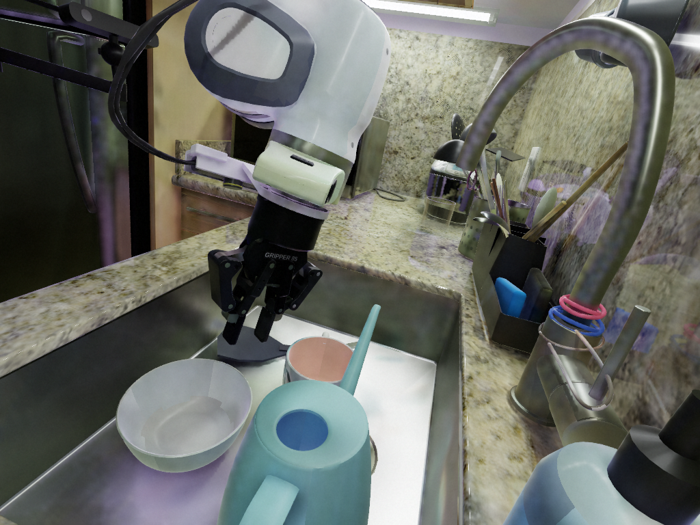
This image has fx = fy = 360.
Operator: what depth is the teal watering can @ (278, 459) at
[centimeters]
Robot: 24.7 cm
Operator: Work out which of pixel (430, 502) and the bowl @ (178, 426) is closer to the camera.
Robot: Pixel (430, 502)
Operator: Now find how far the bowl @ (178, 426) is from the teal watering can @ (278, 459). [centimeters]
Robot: 26.5 cm
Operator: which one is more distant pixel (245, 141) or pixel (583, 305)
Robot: Pixel (245, 141)
